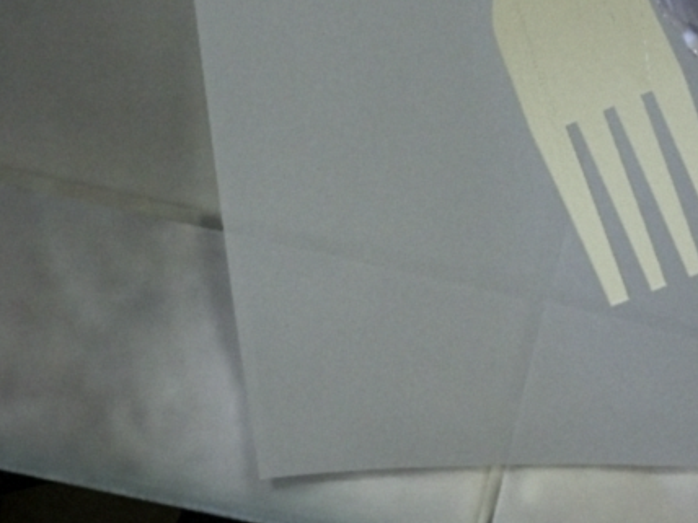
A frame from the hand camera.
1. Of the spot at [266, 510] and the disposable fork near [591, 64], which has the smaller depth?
The disposable fork near [591, 64] is closer.
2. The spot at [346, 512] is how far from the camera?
The spot at [346, 512] sits about 25.2 centimeters away.
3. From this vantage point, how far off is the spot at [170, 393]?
It's roughly 24.9 centimeters from the lens.
